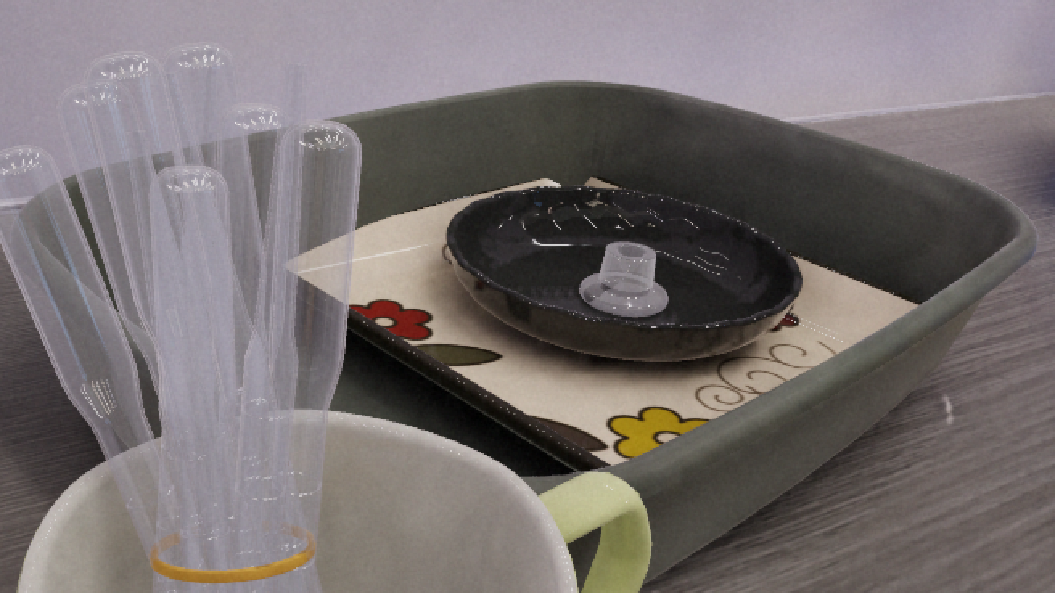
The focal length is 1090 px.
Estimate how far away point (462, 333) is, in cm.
44.8
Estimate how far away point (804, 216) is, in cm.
51.9
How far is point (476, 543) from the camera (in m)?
0.187
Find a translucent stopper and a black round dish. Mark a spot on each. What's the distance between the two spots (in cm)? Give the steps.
Translucent stopper: pixel (618, 282), depth ≈ 46.2 cm
Black round dish: pixel (721, 264), depth ≈ 50.6 cm
Difference across the image ≈ 5.6 cm
Depth difference = 50.6 - 46.2 = 4.4 cm
Straight-line distance = √(difference across the image² + depth difference²) = √(5.6² + 4.4²) = 7.1 cm
